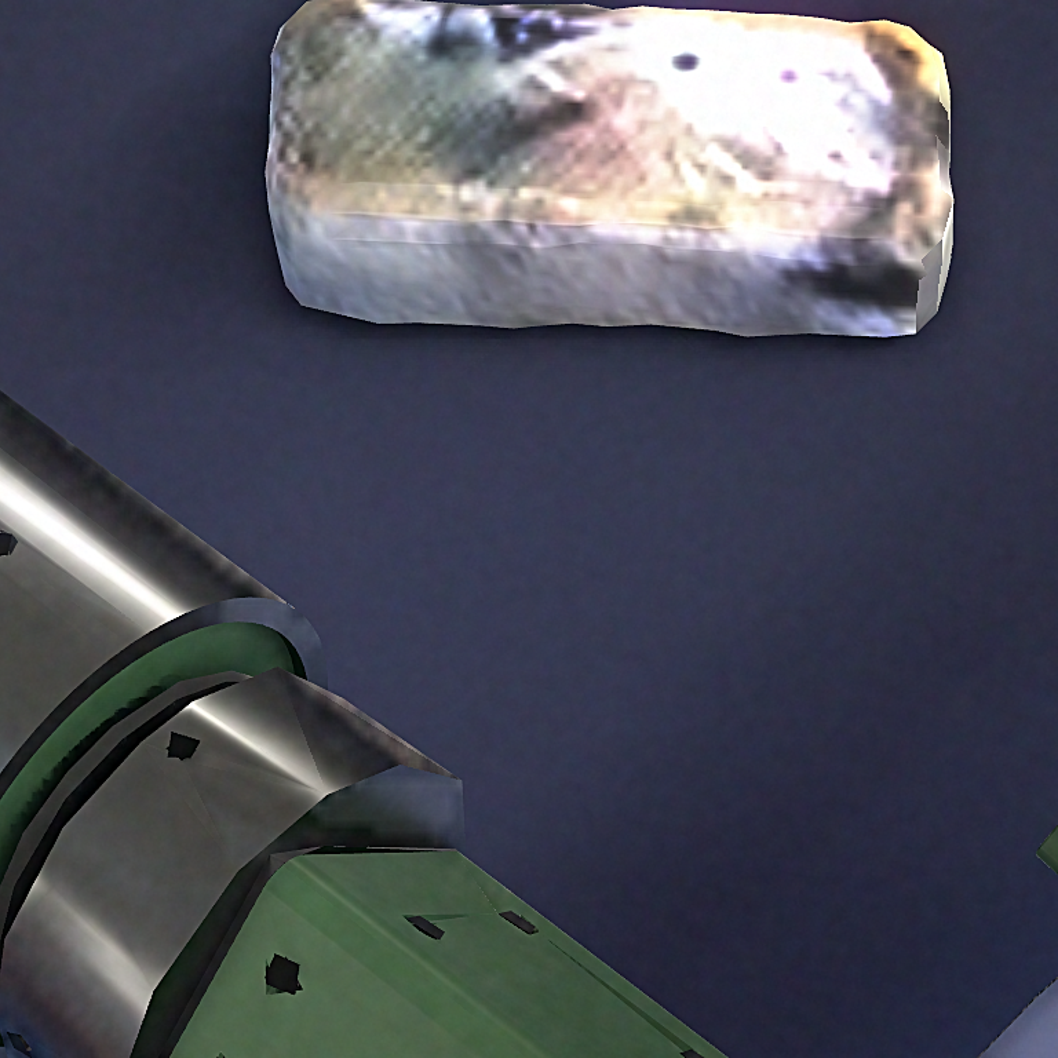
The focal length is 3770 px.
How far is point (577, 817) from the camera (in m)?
0.68
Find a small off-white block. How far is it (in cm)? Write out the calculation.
Pixel: (817, 179)
Edge pixels: (267, 156), (950, 179)
Span in pixels = sqrt((950 - 267)^2 + (179 - 156)^2) = 683 px
True span: about 12.3 cm
Depth = focal length * true span / span in pixels = 3770 * 12.3 / 683 = 67.9 cm
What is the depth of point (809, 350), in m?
0.71
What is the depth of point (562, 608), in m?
0.69
